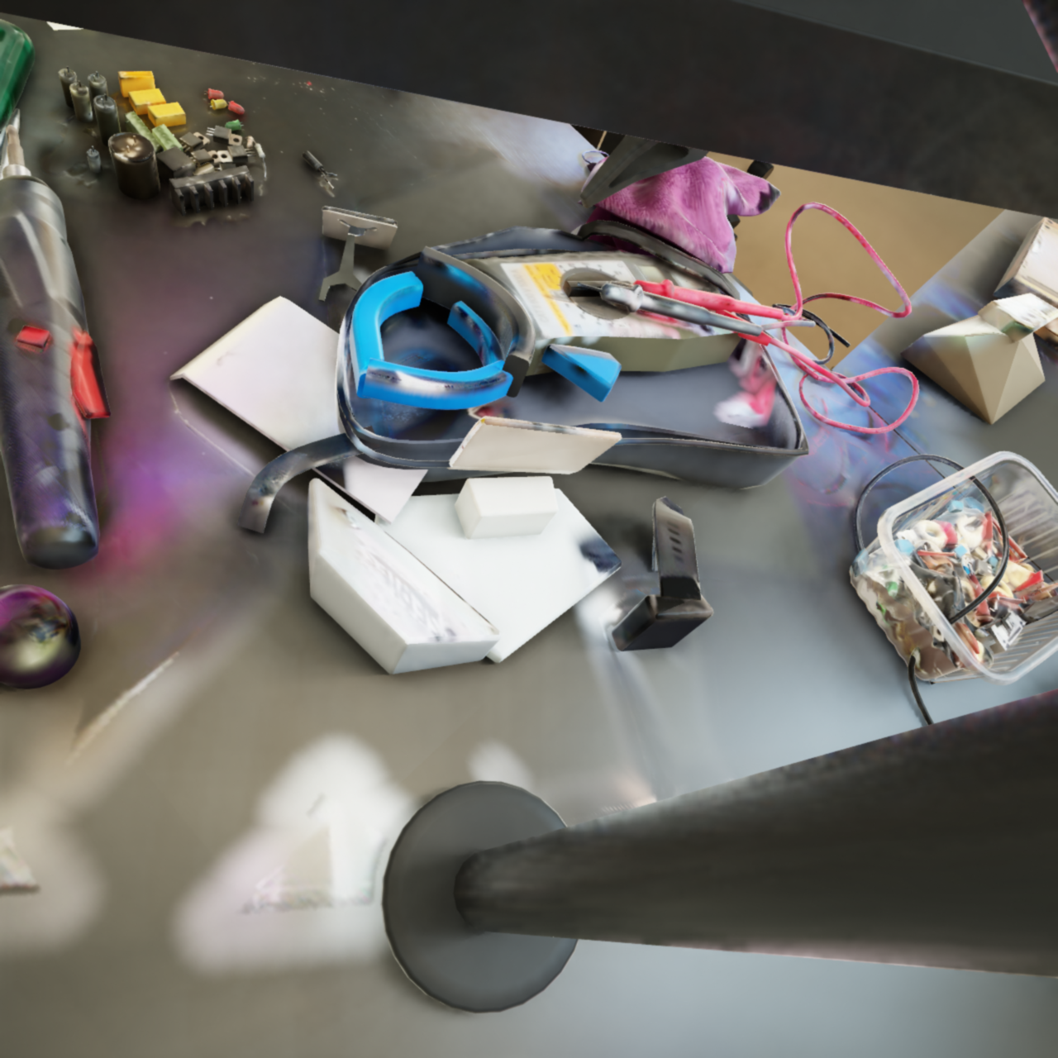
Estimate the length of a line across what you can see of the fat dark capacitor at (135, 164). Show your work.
Actual size ~ 2.3 cm
Edge pixels: (114, 170), (156, 160)
Apparent size = sqrt((156 - 114)**2 + (170 - 160)**2) = 43 px
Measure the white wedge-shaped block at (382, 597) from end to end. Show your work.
Actual size ~ 9.3 cm
Edge pixels: (307, 531), (457, 663)
Apparent size = sqrt((457 - 307)**2 + (663 - 531)**2) = 200 px
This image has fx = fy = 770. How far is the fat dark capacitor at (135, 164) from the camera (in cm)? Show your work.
Depth = focal length * actual size / apparent size = 770 * 2.3 / 43 = 41.2 cm
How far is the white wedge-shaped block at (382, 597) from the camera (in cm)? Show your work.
Depth = focal length * actual size / apparent size = 770 * 9.3 / 200 = 35.8 cm
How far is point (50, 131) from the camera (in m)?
0.442
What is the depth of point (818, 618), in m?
0.456
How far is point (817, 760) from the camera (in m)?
0.125
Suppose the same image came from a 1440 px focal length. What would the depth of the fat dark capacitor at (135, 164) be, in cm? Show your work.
Depth = focal length * actual size / apparent size = 1440 * 2.3 / 43 = 77.0 cm
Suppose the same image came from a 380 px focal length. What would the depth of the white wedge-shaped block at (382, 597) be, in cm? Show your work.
Depth = focal length * actual size / apparent size = 380 * 9.3 / 200 = 17.7 cm
